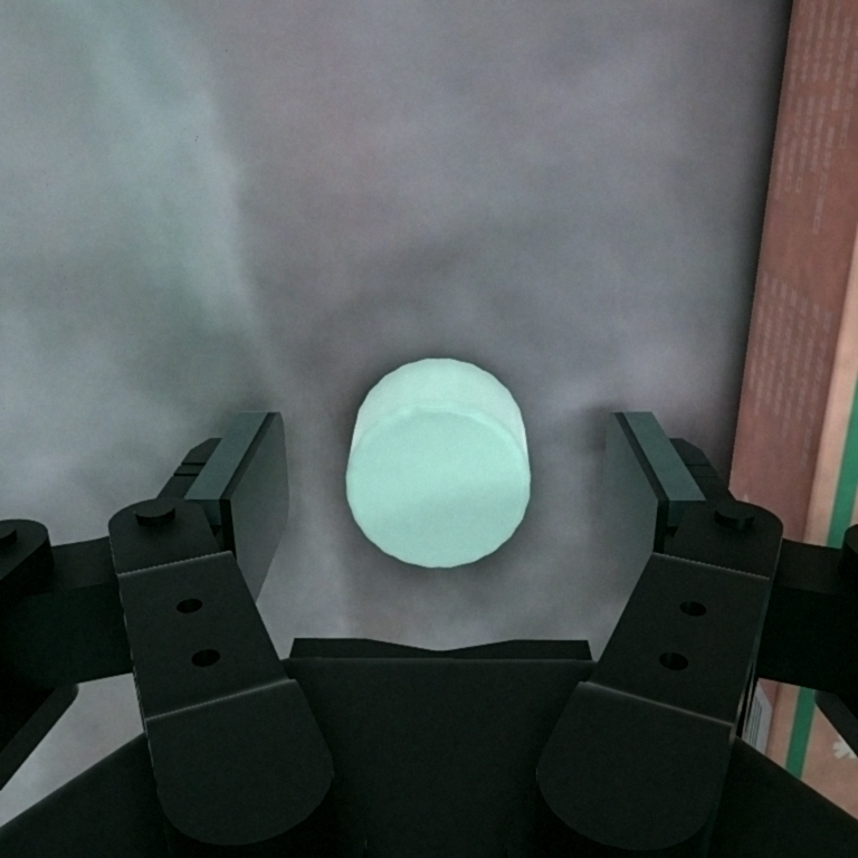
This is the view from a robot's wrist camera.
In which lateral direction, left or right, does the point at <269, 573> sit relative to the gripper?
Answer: left
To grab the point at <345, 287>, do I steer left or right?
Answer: left
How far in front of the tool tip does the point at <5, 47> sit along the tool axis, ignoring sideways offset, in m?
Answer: around 0.012 m
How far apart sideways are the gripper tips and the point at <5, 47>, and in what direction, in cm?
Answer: 7.3 cm left
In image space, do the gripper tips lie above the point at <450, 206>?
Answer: no
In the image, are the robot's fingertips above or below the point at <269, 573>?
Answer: above
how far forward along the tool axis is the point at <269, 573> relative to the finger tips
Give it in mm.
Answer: around 12 mm
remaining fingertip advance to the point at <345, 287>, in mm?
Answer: around 12 mm
